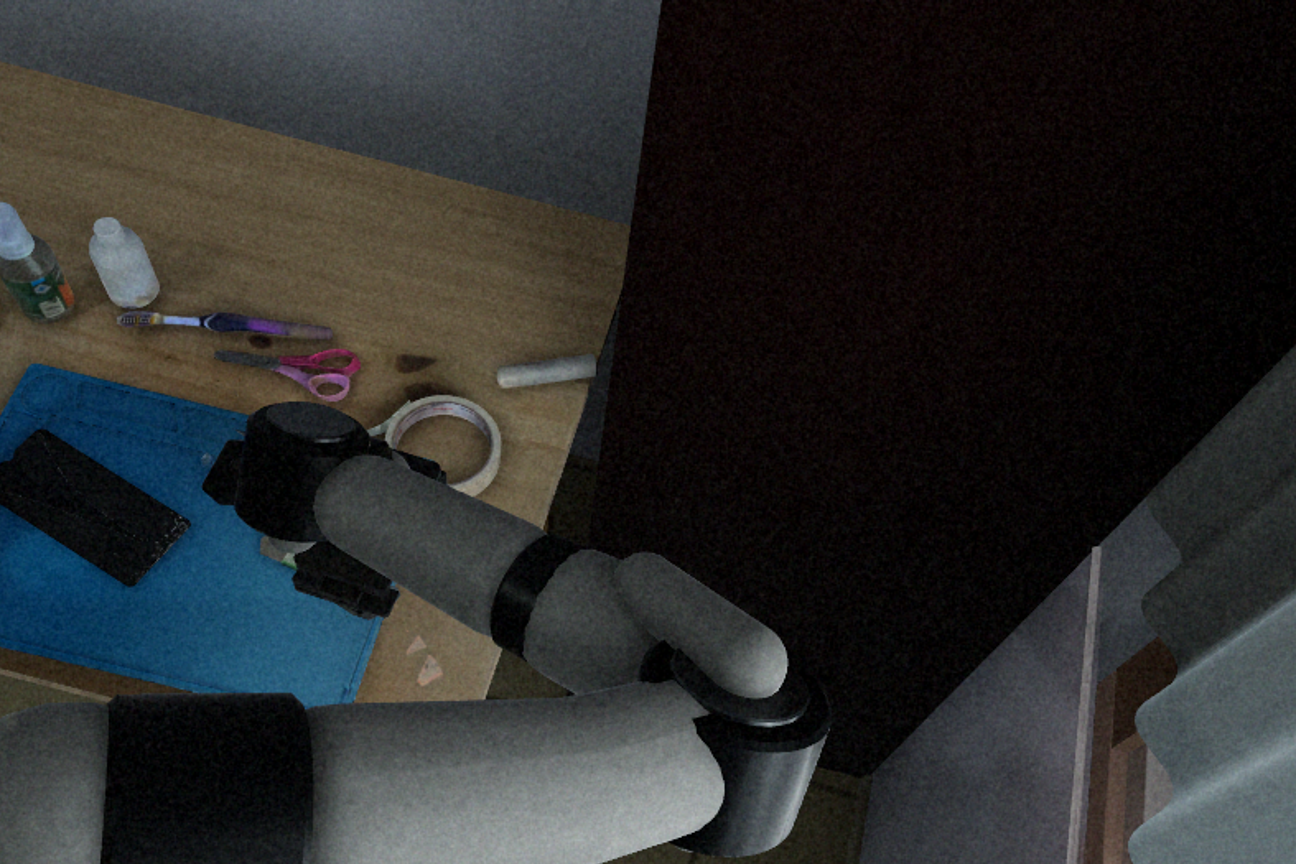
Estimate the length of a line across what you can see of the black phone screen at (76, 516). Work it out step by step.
Actual size ≈ 7.3 cm
Edge pixels: (60, 543), (107, 469)
Size in pixels = √((107 − 60)² + (543 − 469)²) = 88 px
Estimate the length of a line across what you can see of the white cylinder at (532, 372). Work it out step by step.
Actual size ≈ 9.3 cm
Edge pixels: (497, 377), (597, 364)
Size in pixels = √((597 − 497)² + (377 − 364)²) = 101 px
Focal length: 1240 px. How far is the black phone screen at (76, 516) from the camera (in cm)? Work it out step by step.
Depth = focal length × actual size / size in pixels = 1240 × 7.3 / 88 = 102.9 cm
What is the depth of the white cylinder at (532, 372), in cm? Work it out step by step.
Depth = focal length × actual size / size in pixels = 1240 × 9.3 / 101 = 114.2 cm
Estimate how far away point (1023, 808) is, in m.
1.161
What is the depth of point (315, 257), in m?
1.182
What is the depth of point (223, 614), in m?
1.003
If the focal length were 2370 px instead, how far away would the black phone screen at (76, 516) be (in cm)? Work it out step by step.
Depth = focal length × actual size / size in pixels = 2370 × 7.3 / 88 = 196.6 cm
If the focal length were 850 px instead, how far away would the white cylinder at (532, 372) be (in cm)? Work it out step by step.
Depth = focal length × actual size / size in pixels = 850 × 9.3 / 101 = 78.3 cm
